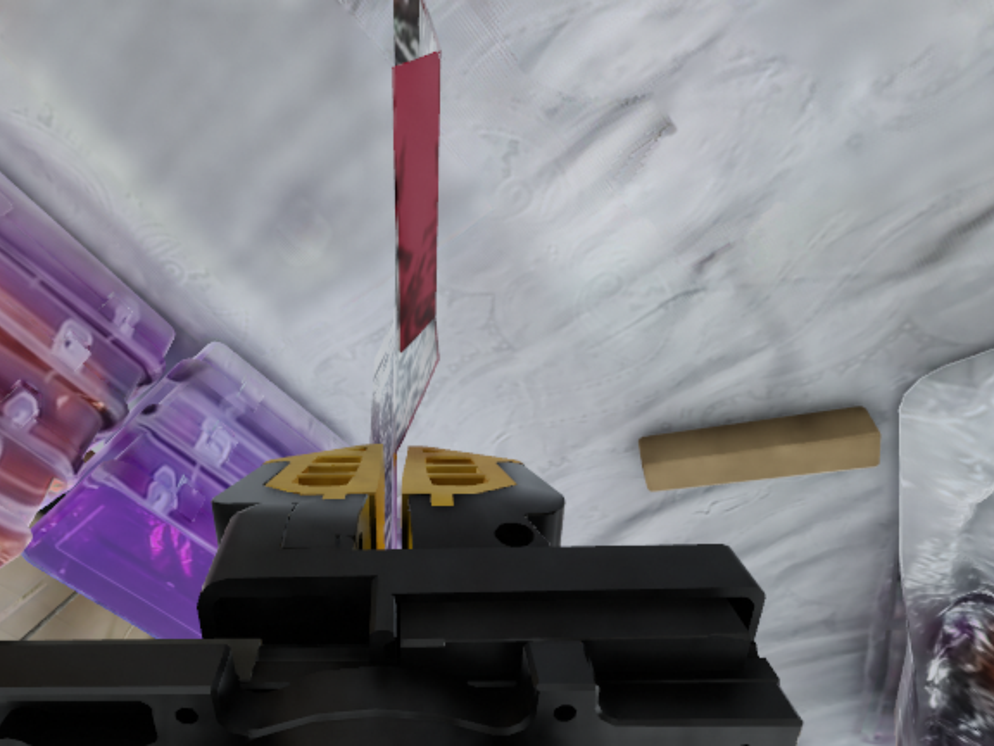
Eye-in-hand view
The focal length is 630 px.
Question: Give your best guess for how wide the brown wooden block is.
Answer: 33 mm

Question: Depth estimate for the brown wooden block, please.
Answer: 335 mm

